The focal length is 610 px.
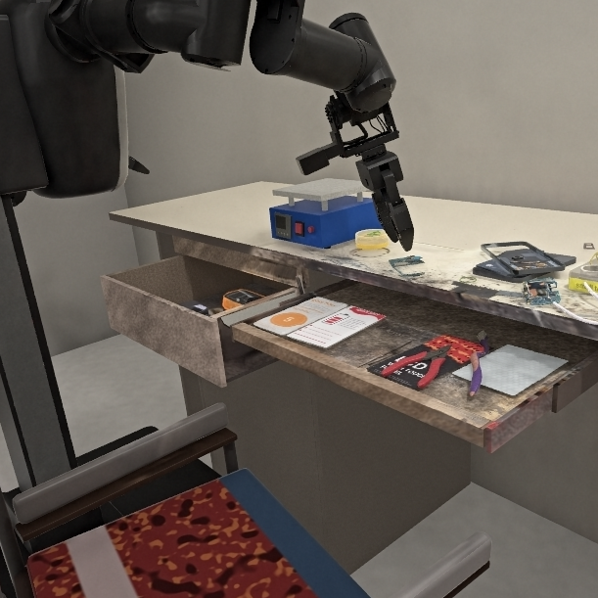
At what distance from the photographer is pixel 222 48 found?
74.4 cm

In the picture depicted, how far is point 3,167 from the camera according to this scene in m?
1.05

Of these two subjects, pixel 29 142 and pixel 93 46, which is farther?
pixel 29 142

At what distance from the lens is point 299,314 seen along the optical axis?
1.13m

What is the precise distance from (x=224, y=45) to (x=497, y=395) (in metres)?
0.56

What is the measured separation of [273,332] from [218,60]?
1.563 feet

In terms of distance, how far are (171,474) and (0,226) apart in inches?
29.60

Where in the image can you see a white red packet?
[332, 325]

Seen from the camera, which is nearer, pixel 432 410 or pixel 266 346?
pixel 432 410

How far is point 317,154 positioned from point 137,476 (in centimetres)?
60.8

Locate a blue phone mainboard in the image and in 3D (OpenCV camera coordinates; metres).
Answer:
(540,296), at (0.347, -0.004, 0.878)

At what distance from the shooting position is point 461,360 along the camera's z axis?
90.4cm

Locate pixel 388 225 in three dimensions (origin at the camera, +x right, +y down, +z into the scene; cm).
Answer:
(16.3, -13.4, 112.6)

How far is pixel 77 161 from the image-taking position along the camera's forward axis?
3.590 ft

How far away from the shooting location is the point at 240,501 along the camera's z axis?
1051mm

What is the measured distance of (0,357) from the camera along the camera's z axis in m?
1.12

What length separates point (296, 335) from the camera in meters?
1.04

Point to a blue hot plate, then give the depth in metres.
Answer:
(316, 223), 1.216 metres

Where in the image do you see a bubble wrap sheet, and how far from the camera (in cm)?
(516,367), 86.4 cm

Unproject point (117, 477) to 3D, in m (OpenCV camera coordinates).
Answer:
(-0.296, 0.291, 0.999)

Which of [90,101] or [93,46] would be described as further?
[90,101]
